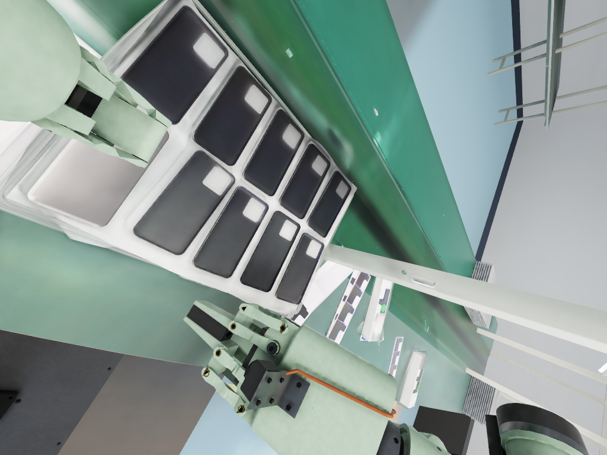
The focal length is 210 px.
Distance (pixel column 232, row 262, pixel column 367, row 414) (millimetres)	326
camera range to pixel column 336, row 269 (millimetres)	694
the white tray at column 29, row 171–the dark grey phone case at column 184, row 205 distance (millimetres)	168
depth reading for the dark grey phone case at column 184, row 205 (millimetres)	358
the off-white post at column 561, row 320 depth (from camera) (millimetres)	289
